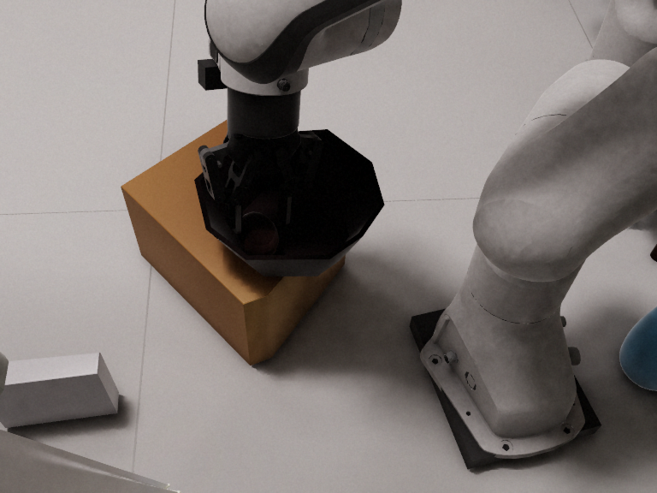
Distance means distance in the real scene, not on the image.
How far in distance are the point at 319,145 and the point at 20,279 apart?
49.2 centimetres

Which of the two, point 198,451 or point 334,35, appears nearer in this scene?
point 334,35

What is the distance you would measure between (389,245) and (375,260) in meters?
0.037

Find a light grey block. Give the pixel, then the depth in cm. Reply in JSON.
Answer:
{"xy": [39, 396], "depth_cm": 78.6}

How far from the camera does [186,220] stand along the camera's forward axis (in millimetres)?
847

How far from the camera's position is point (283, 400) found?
34.31 inches

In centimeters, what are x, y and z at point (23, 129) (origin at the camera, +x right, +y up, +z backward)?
(-50.2, 19.2, -114.3)

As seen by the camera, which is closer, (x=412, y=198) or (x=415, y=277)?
(x=415, y=277)

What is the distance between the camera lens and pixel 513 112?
1.212 meters

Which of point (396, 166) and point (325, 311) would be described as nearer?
point (325, 311)

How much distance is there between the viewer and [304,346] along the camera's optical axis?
91.9 cm

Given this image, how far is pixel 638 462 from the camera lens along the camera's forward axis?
840 millimetres

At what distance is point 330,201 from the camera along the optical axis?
2.841ft

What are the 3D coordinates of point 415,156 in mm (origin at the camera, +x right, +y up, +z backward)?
(143, 148, -1139)

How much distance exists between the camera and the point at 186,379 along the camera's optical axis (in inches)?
34.79

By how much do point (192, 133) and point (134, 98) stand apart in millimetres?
138

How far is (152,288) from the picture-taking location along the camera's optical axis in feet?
3.167

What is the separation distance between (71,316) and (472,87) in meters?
0.781
